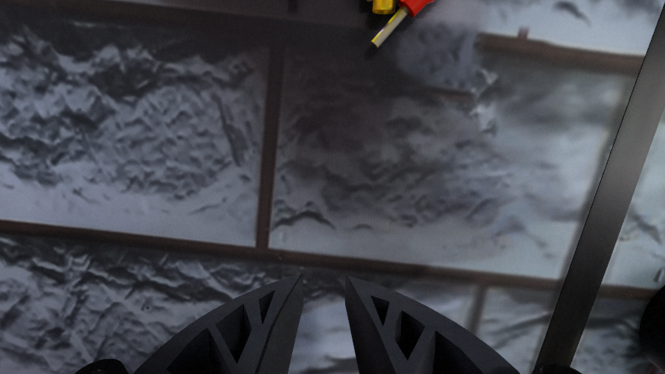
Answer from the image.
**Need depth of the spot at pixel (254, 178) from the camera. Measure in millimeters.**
147 mm

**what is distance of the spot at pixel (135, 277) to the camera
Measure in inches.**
6.1 in

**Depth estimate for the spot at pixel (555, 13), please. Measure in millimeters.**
137 mm

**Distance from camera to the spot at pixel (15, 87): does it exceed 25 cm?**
nope

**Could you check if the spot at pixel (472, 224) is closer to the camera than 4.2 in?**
nope

